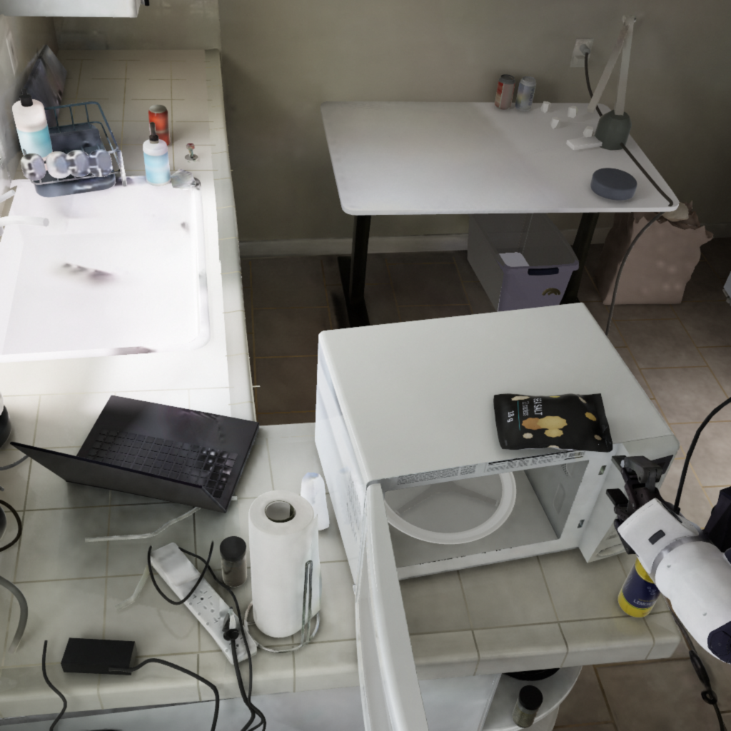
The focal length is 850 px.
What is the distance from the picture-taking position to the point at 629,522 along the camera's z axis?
1.039 metres

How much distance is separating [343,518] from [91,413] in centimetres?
61.0

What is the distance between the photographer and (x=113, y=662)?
132.5 centimetres

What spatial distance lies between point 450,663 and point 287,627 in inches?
10.90

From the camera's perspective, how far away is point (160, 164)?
236.7 centimetres

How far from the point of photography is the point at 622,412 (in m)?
1.416

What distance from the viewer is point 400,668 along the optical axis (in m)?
1.051

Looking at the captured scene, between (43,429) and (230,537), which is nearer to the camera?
(230,537)

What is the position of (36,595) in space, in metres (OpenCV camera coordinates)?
(-0.559, 0.390, 1.437)

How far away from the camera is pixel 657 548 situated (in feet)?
3.400

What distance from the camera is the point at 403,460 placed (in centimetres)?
130.6

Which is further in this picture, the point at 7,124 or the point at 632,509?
the point at 7,124

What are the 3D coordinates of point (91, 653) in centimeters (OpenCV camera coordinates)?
(-43.2, 45.4, 133.4)

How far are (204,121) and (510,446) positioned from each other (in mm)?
1825

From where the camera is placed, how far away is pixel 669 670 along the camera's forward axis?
243.8 centimetres

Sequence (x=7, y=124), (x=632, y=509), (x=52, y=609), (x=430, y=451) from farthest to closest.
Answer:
(x=7, y=124), (x=52, y=609), (x=430, y=451), (x=632, y=509)

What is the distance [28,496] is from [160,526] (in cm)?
26.2
